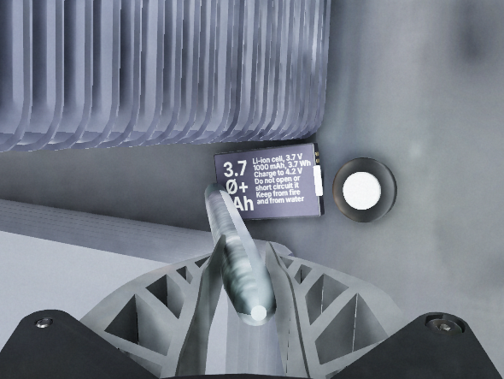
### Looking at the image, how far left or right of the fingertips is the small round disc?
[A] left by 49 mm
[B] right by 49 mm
[B] right by 49 mm

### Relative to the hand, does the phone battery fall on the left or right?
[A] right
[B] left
[A] right

